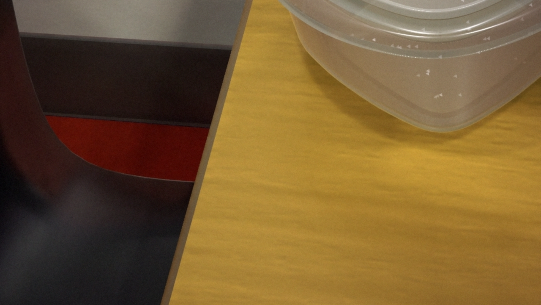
The nearer to the camera, of the surface at column 50, row 255 and the surface at column 83, row 51, is the surface at column 50, row 255.
The surface at column 322, row 187 has a depth from the camera of 0.602 metres.
In camera coordinates, the surface at column 137, row 42 has a depth of 1.555 metres.
The camera sees the surface at column 211, row 242 at a depth of 0.591 metres.
